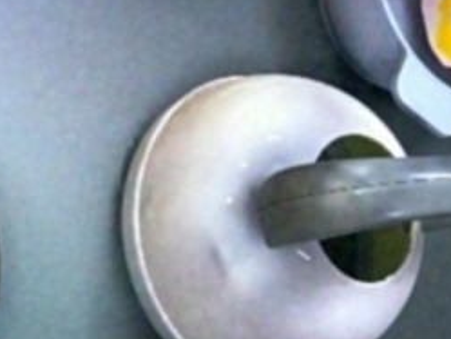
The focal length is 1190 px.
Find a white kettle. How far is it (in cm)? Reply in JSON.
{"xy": [292, 220], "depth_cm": 39.7}
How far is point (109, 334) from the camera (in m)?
0.44
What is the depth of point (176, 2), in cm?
48.4
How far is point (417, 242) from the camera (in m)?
0.46
